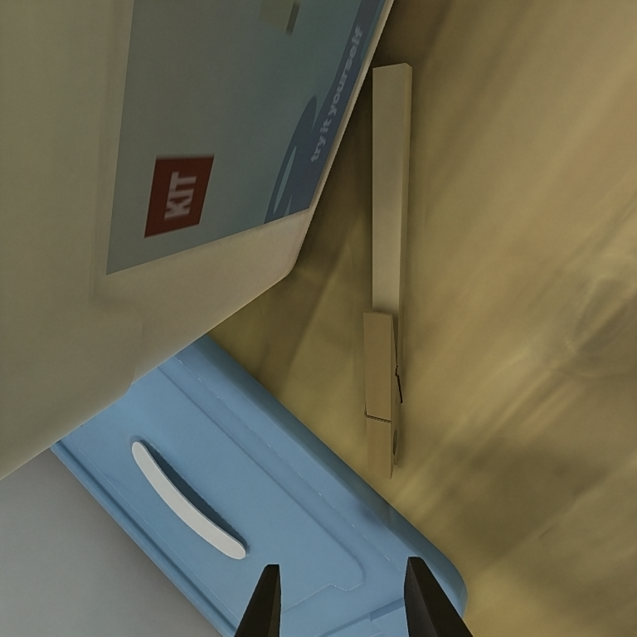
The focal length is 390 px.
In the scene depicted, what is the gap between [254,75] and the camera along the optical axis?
8.5cm

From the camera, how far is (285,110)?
0.104 m

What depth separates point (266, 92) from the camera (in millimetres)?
92

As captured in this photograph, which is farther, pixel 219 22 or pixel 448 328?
pixel 448 328

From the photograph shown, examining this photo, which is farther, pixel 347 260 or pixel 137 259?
pixel 347 260

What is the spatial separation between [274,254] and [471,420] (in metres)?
0.115

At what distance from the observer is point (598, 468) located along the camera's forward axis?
0.520 ft

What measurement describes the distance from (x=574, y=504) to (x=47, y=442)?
0.197 meters

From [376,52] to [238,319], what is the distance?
142 mm

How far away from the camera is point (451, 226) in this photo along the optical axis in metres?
0.152

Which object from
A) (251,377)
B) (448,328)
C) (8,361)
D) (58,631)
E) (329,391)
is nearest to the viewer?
(8,361)

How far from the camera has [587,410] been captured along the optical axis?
0.153 metres

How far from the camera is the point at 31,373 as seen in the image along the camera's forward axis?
72 millimetres

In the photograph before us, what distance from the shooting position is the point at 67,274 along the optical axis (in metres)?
0.067

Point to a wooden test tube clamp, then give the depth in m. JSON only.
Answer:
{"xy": [385, 132], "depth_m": 0.142}

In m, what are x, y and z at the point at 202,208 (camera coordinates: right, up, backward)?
(-0.028, 0.027, -0.095)

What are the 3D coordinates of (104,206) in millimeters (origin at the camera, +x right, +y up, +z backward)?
(-38, 20, -70)

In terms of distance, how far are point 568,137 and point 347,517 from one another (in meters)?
0.203
